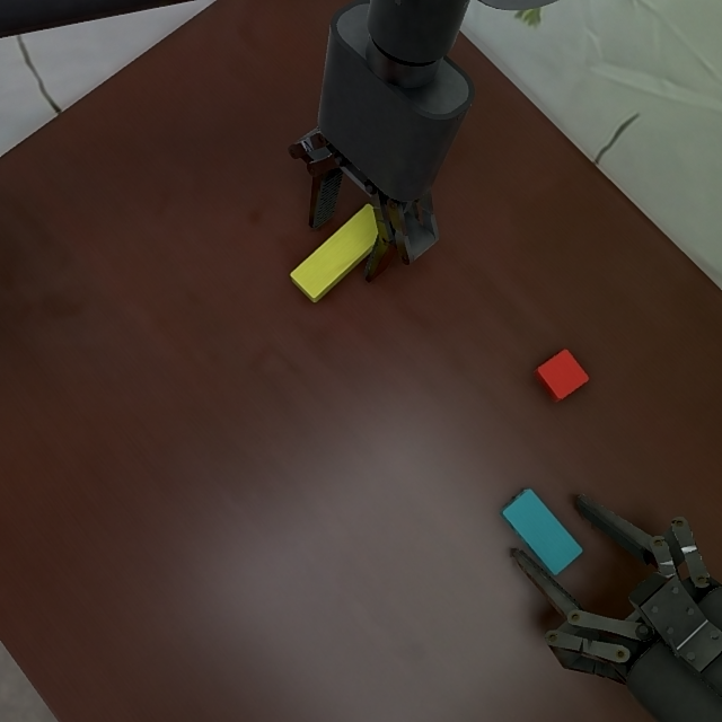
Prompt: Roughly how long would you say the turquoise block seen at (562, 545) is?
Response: 60 millimetres

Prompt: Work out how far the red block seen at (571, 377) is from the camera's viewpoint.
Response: 564 millimetres

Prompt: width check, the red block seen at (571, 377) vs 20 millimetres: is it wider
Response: yes

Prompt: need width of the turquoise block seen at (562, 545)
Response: 30 millimetres

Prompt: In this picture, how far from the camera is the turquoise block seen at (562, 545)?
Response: 538 millimetres

